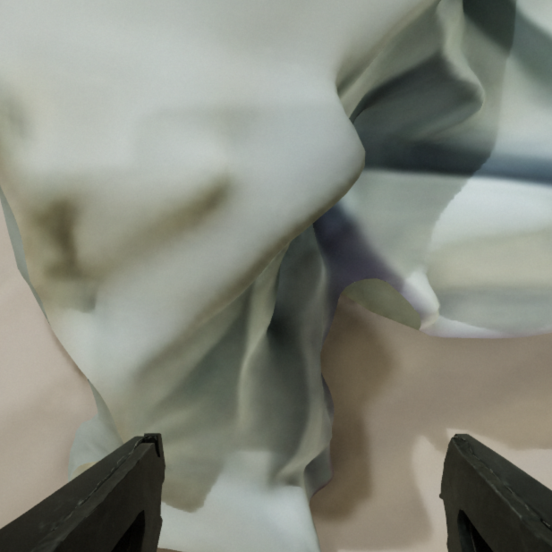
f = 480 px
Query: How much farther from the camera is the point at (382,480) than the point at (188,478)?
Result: About 3.7 centimeters.
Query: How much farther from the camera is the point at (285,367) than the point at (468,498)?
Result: About 6.1 centimeters.
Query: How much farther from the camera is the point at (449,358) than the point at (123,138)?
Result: About 10.0 centimeters.
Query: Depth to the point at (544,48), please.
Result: Close to 12.3 centimeters.
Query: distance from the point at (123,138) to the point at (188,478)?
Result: Roughly 10.8 centimeters.
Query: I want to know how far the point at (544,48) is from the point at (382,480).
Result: That's roughly 15.7 centimeters.
